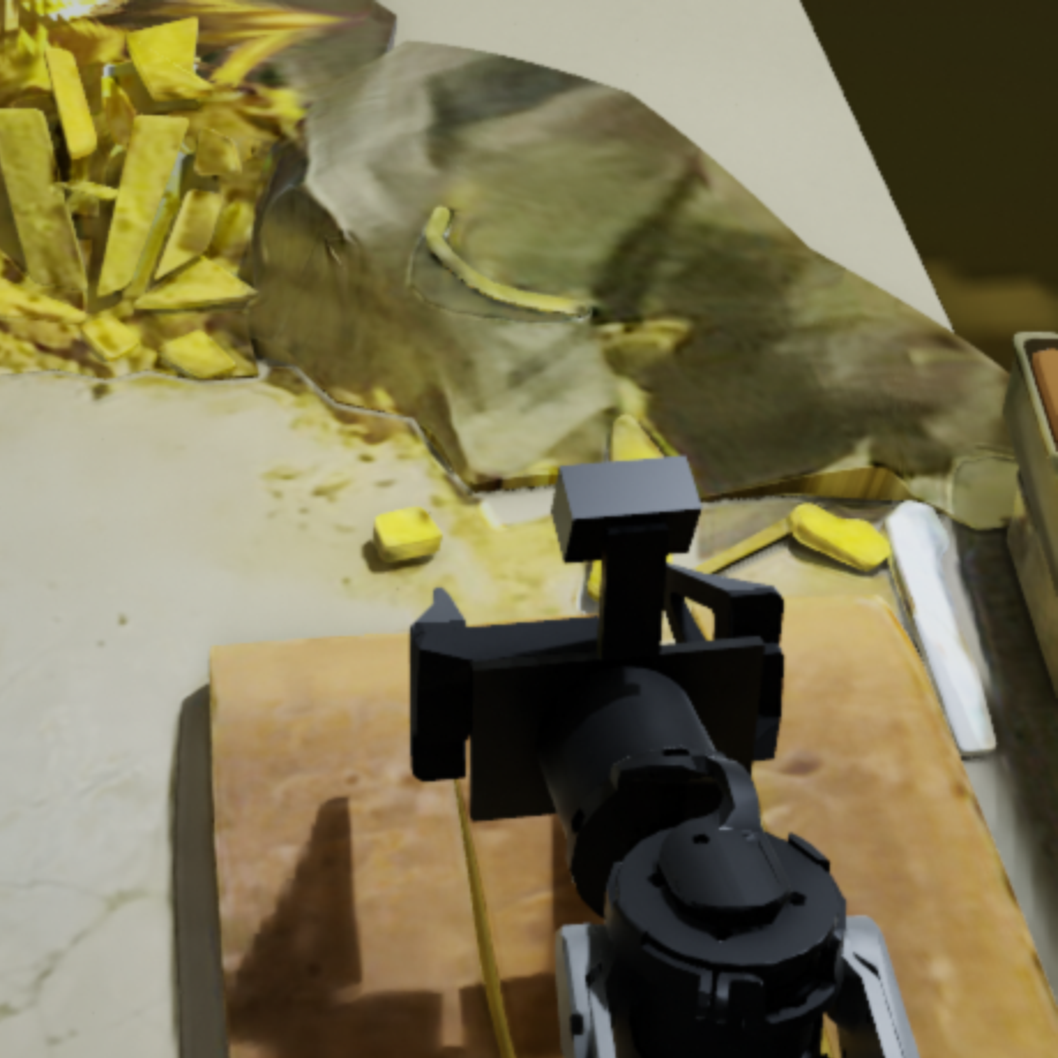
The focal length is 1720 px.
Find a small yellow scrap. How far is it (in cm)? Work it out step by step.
Pixel: (849, 545)
Edge pixels: (790, 512), (886, 556)
Span in pixels = √((886 - 790)² + (556 - 512)²) = 106 px
Physical span ≈ 5.2 cm
Depth = focal length × physical span / span in pixels = 1720 × 5.2 / 106 = 84.4 cm
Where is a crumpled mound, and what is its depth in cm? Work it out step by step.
Pixel: (505, 217)
Edge pixels: (289, 126), (880, 500)
Span in pixels = √((880 - 289)² + (500 - 126)²) = 699 px
Physical span ≈ 37.5 cm
Depth = focal length × physical span / span in pixels = 1720 × 37.5 / 699 = 92.3 cm
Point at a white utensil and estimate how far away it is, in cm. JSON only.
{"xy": [925, 531], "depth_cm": 87.0}
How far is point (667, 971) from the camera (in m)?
0.469
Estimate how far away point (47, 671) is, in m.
0.823
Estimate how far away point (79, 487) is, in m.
0.894
